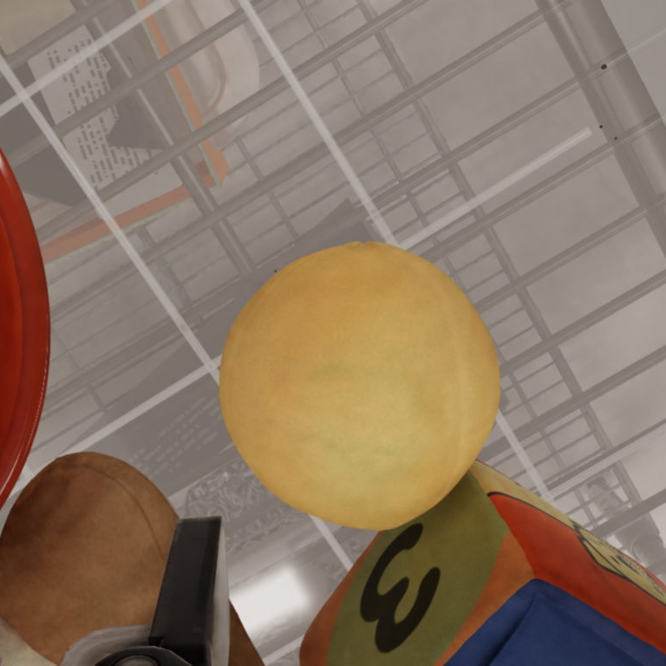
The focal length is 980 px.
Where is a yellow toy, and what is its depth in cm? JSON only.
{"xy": [310, 398], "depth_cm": 20.7}
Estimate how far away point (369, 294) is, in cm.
21.1
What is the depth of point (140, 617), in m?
0.234
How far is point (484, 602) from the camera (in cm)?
20.5
